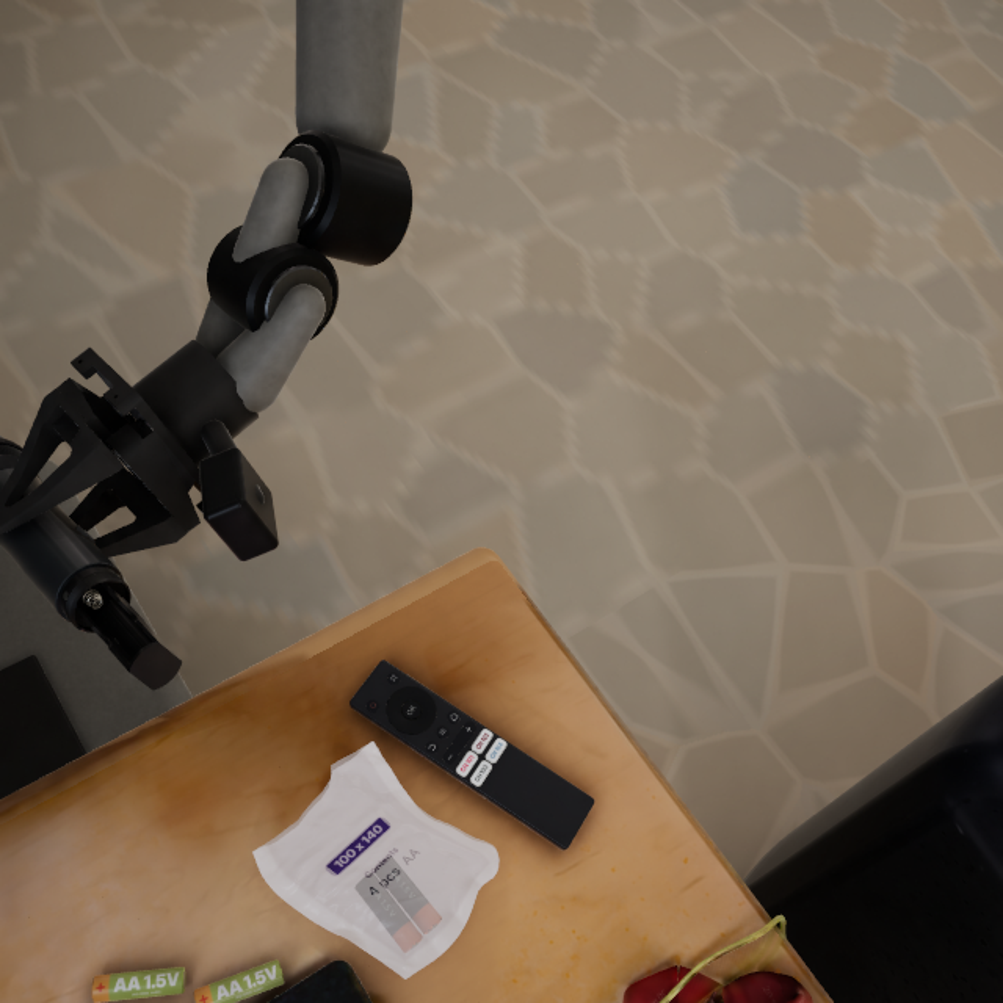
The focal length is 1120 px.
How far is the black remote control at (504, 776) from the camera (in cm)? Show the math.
True span ≈ 17.2 cm
Opposite edges: (363, 682), (581, 827)
Span in pixels = √((581 − 363)² + (827 − 682)²) = 262 px
Distance from the camera = focal length × true span ÷ span in pixels = 1120 × 17.2 ÷ 262 = 73.5 cm
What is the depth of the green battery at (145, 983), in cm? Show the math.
True span ≈ 5.0 cm
Opposite edges: (92, 989), (184, 980)
Span in pixels = √((184 − 92)² + (989 − 980)²) = 92 px
Distance from the camera = focal length × true span ÷ span in pixels = 1120 × 5.0 ÷ 92 = 60.9 cm
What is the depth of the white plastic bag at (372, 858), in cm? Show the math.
True span ≈ 12.1 cm
Opposite edges: (310, 804), (459, 934)
Span in pixels = √((459 − 310)² + (934 − 804)²) = 198 px
Distance from the camera = focal length × true span ÷ span in pixels = 1120 × 12.1 ÷ 198 = 68.4 cm
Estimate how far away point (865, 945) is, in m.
1.132
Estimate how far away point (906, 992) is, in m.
1.106
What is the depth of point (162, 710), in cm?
134.2
